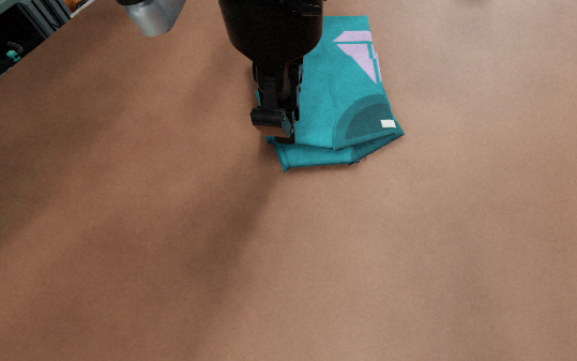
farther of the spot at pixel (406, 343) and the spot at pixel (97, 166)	The spot at pixel (97, 166)
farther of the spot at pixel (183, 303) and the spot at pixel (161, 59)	The spot at pixel (161, 59)
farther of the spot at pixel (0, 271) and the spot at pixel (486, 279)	The spot at pixel (0, 271)
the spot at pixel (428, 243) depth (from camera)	31.8 cm
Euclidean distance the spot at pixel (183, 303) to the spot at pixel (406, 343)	20.8 cm
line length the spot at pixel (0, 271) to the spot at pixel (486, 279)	46.9 cm
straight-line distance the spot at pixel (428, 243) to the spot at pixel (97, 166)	38.0 cm
